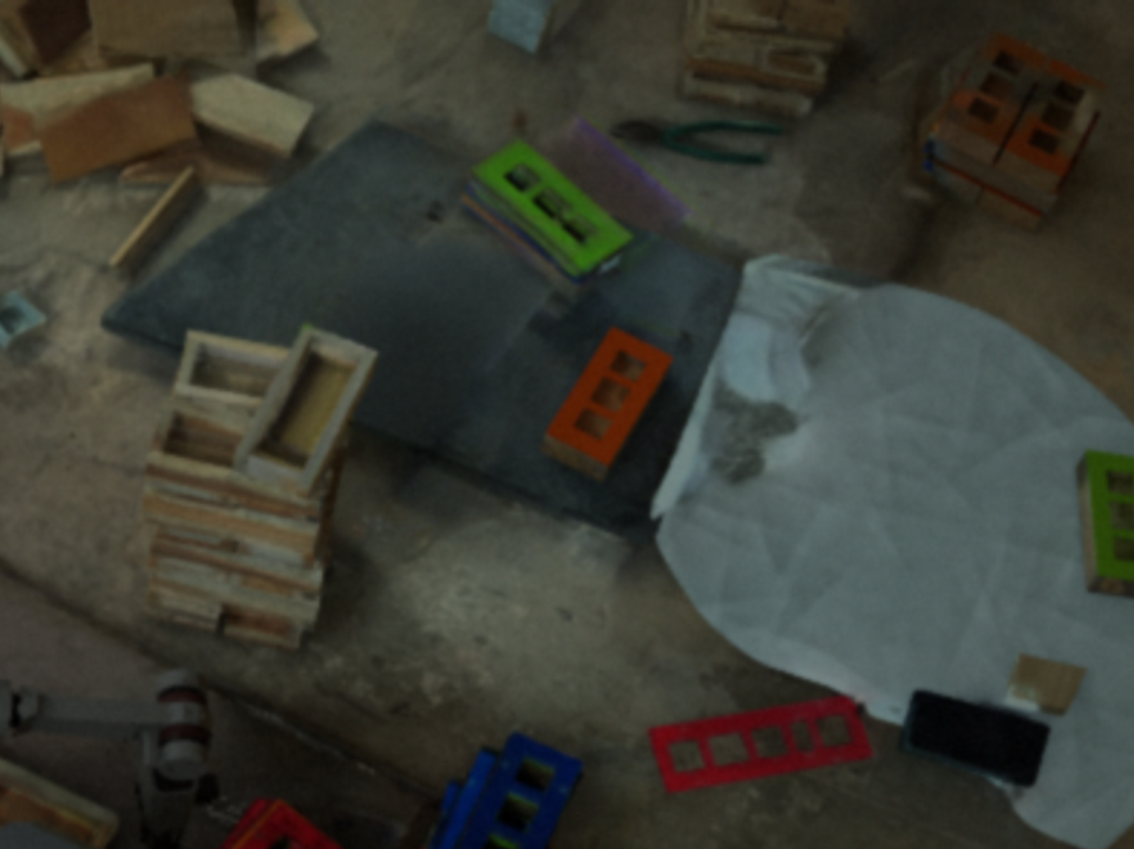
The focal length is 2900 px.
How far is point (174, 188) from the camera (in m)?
3.451
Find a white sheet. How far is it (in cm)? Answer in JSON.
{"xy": [876, 482], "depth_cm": 345.6}
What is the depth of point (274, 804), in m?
2.968
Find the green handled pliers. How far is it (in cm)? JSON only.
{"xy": [628, 128], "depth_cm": 367.7}
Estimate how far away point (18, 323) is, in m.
3.327
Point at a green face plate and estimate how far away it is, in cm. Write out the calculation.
Position in the image: (551, 228)
Endpoints: (492, 152), (610, 256)
Apparent size = sqrt((610 - 492)^2 + (256 - 152)^2) = 157 px
True size ≈ 19.7 cm
Distance = focal length * true size / apparent size = 2900 * 19.7 / 157 = 363.9 cm
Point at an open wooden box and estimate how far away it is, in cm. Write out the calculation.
Position in the image: (306, 407)
Endpoints: (266, 394), (341, 433)
Apparent size = sqrt((341 - 266)^2 + (433 - 394)^2) = 85 px
True size ≈ 8.5 cm
Distance = focal length * true size / apparent size = 2900 * 8.5 / 85 = 290.0 cm
